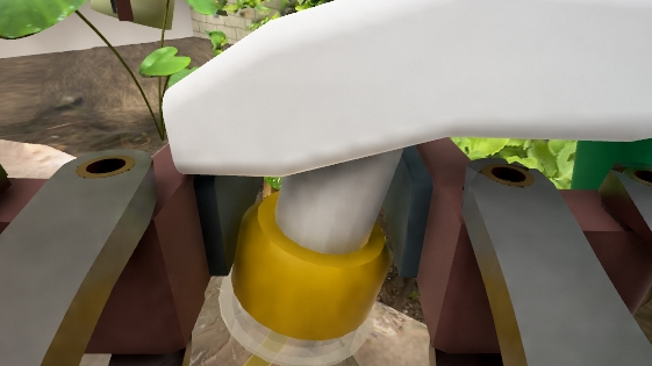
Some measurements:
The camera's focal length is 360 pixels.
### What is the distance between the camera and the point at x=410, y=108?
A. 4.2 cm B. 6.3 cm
A.

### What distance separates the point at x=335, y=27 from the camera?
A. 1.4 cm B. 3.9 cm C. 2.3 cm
B.

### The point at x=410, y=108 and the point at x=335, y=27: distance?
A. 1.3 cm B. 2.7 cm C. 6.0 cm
A.

